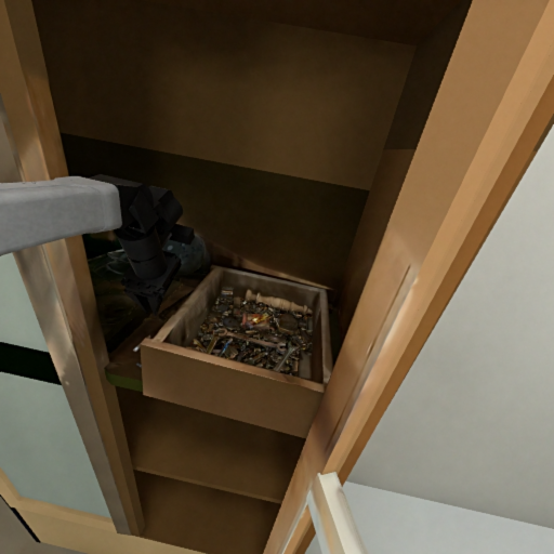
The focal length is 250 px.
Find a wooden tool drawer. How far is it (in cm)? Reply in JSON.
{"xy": [264, 387], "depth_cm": 38.7}
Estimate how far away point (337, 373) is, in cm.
32.7
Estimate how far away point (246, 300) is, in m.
0.65
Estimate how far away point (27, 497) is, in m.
0.82
